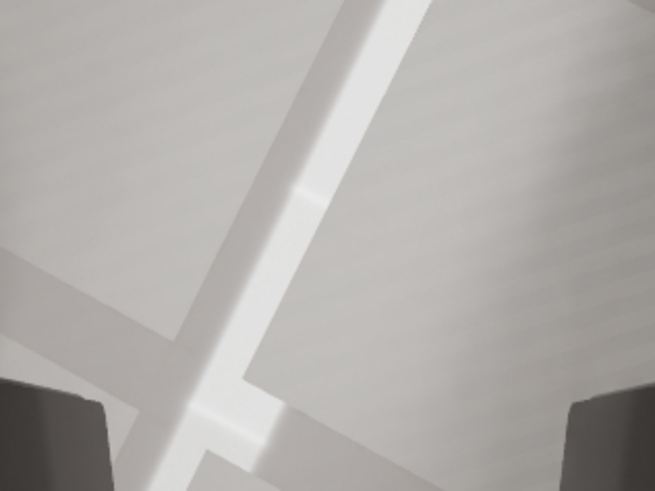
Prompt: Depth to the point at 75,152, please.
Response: roughly 8.0 inches

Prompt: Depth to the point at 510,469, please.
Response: roughly 7.6 inches

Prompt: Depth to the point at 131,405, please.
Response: roughly 8.0 inches

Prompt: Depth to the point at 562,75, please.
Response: roughly 7.5 inches

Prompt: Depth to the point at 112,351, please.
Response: roughly 8.0 inches

